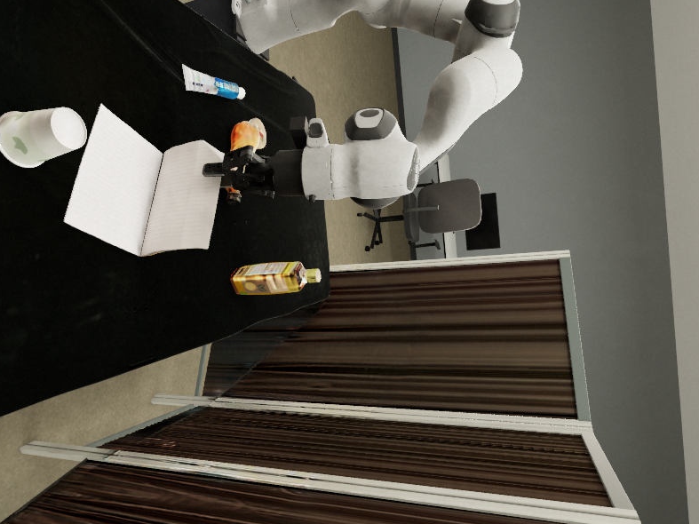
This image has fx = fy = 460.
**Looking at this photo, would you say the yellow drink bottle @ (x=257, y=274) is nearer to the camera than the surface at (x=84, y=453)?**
Yes.

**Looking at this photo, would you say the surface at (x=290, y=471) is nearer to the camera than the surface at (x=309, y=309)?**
Yes.

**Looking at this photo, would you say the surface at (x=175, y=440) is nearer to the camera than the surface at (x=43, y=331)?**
No.

